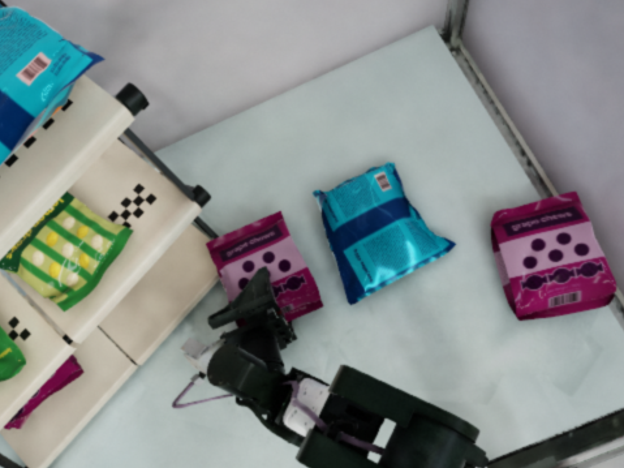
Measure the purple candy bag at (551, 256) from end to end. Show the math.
Physical size ≈ 17.3 cm
Endpoints: (537, 200), (566, 313)
Size in pixels = √((566 − 537)² + (313 − 200)²) = 117 px
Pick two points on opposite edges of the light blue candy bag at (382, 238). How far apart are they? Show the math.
Physical size ≈ 17.7 cm
Endpoints: (350, 178), (403, 276)
Size in pixels = √((403 − 350)² + (276 − 178)²) = 111 px
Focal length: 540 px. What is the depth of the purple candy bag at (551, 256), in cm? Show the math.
Depth = focal length × physical size ÷ size in pixels = 540 × 17.3 ÷ 117 = 79.8 cm
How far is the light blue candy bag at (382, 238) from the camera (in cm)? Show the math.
Depth = focal length × physical size ÷ size in pixels = 540 × 17.7 ÷ 111 = 86.1 cm
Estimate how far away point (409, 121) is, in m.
0.925
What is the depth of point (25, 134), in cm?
46.3
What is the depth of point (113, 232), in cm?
68.8
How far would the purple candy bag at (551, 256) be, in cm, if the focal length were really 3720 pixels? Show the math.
Depth = focal length × physical size ÷ size in pixels = 3720 × 17.3 ÷ 117 = 550.1 cm
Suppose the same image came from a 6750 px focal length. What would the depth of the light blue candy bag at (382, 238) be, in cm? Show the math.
Depth = focal length × physical size ÷ size in pixels = 6750 × 17.7 ÷ 111 = 1076.4 cm
